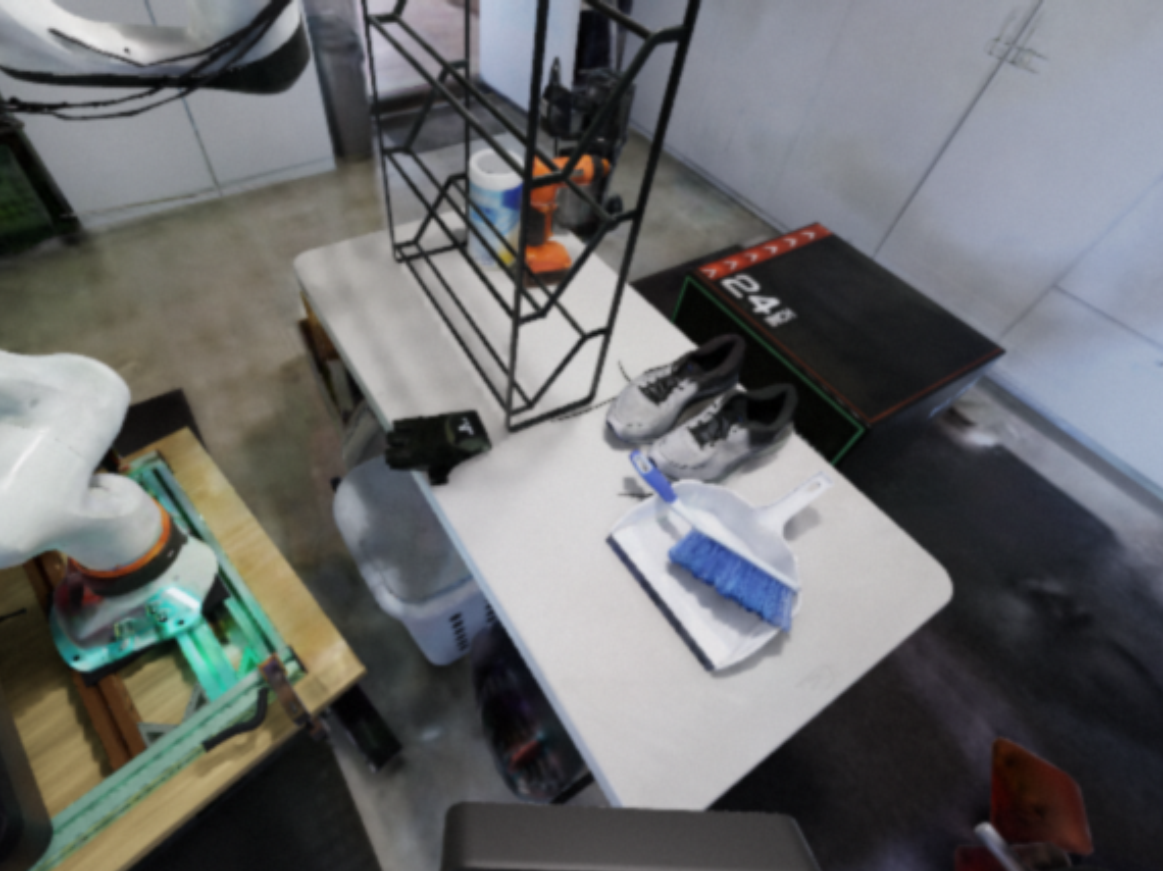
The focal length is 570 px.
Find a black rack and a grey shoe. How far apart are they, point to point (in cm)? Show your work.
Black rack: at (558, 172), depth ≈ 62.1 cm
Grey shoe: at (729, 419), depth ≈ 91.2 cm
Gap across the image ≈ 39.4 cm
Depth gap = 91.2 - 62.1 = 29.1 cm
Straight-line distance = √(gap across the image² + depth gap²) = √(39.4² + 29.1²) = 49.0 cm
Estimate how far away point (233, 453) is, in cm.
193.5
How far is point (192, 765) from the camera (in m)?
0.770
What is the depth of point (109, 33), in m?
0.490
